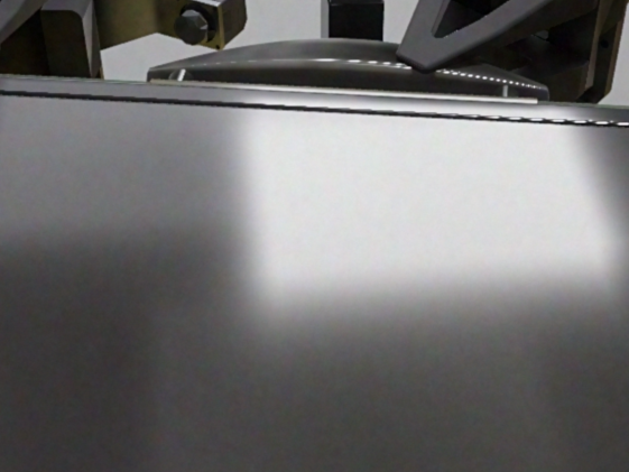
Please report the distance between the lens and pixel column 434, row 199.
=> 47.4 centimetres
What depth would a depth sensor at the camera report for pixel column 471, row 151?
=> 49.4 centimetres
If I'm looking through this camera, how far away is pixel column 145, row 224?
=> 46.4 centimetres
Report the depth value at pixel column 566, row 85.
=> 57.4 centimetres
Pixel column 15, row 327: less than 61 centimetres from camera?
=> yes
How far into the scene is pixel column 489, row 409, counting from the camera?
=> 40.1 centimetres
